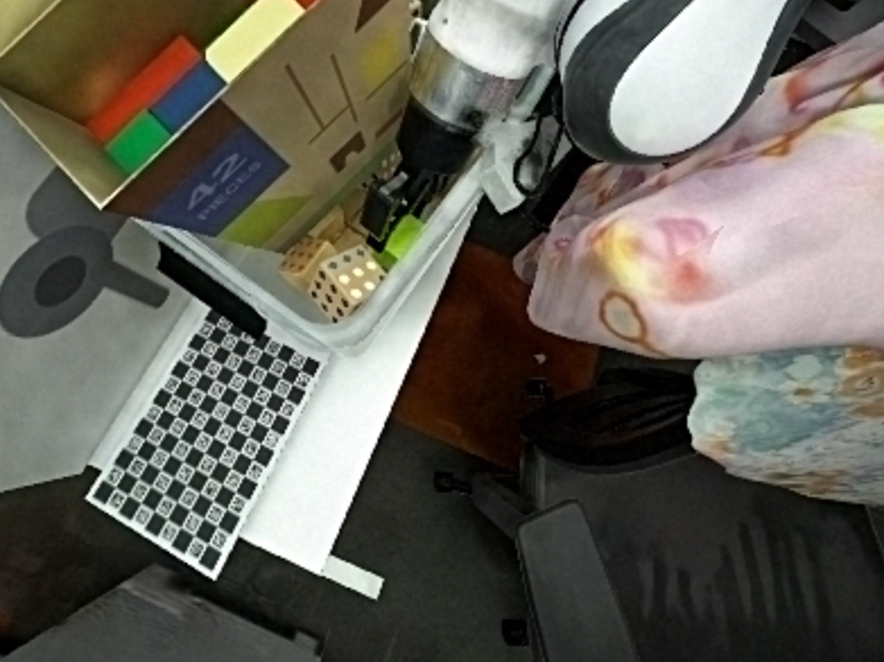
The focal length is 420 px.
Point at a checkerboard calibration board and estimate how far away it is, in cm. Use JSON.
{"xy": [224, 387], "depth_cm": 55.0}
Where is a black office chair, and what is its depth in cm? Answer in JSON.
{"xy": [618, 525], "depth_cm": 63.4}
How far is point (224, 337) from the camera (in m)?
0.572
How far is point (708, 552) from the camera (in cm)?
62.6
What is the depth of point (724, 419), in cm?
27.9
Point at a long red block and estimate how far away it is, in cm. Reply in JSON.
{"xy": [175, 55], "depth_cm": 27.9}
